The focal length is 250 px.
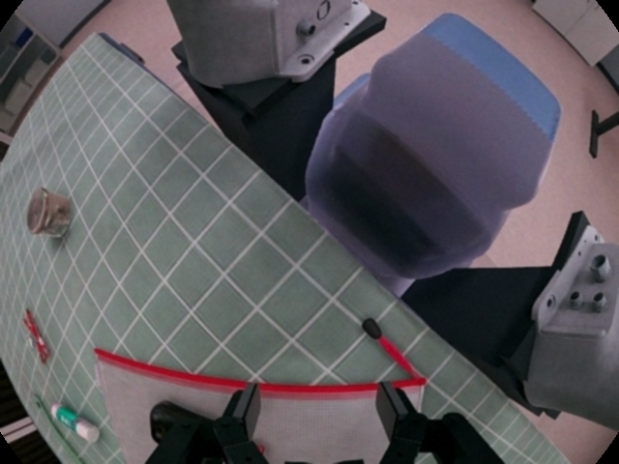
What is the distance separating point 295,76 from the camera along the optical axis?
20.3cm

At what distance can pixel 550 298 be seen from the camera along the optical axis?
0.166 m

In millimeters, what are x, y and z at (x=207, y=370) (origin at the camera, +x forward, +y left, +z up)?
(191, 91, -124)

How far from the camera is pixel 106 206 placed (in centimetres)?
21.6

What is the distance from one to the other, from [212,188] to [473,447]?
0.818ft

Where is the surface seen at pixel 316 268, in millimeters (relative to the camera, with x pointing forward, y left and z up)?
(199, -6, -29)

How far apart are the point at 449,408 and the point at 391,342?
10.2cm

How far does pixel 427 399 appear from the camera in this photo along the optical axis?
179mm

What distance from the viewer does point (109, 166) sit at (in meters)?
0.222

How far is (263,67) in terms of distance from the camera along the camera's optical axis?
19.3cm

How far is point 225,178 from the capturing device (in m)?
0.212

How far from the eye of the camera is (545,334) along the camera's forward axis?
152 mm

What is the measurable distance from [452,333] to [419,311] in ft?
0.493

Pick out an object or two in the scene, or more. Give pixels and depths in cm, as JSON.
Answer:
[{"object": "round container", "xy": [52, 223], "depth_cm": 19.0}]

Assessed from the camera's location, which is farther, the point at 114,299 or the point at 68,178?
the point at 68,178

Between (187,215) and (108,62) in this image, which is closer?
(187,215)

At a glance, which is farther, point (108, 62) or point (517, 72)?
point (108, 62)

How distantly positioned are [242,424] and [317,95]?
1.114 ft
